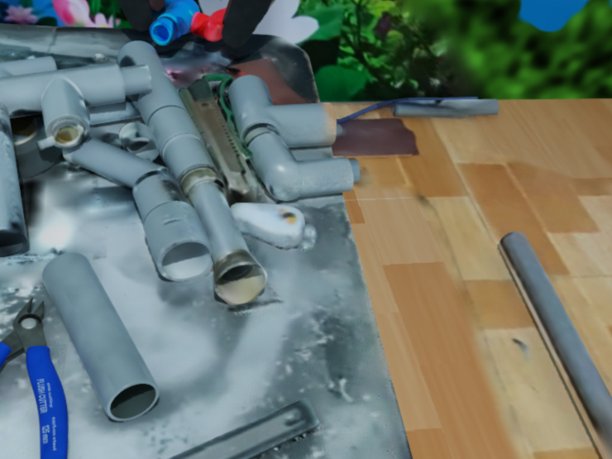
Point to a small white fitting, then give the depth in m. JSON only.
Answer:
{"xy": [277, 222], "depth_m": 0.494}

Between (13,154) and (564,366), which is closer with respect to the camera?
(13,154)

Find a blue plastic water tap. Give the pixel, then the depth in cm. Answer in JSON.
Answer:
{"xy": [207, 27], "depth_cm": 65.7}

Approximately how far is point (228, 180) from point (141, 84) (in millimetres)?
102

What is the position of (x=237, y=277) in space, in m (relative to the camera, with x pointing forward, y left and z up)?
(0.466, 0.038, -0.027)

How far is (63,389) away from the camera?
0.393m

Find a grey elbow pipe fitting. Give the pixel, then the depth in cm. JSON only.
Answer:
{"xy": [324, 175], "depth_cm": 52.8}

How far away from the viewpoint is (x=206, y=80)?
0.603 meters

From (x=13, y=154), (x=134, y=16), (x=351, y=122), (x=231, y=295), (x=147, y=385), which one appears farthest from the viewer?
(x=351, y=122)

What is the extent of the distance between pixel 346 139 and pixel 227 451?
31.41 inches

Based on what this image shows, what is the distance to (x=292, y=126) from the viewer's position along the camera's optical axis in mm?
564

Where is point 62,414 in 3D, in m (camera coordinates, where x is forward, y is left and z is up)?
(0.379, 0.111, -0.085)

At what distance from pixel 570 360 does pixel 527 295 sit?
0.103 metres

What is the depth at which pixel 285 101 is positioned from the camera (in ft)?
2.067

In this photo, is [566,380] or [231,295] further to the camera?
[566,380]

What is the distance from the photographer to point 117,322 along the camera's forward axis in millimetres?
406

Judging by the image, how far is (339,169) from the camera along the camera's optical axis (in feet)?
1.745

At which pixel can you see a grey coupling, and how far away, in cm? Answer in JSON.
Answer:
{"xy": [177, 222], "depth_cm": 46.0}

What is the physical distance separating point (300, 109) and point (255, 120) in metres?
0.035

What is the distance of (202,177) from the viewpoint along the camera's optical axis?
497 mm

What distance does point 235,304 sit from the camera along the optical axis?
457 mm
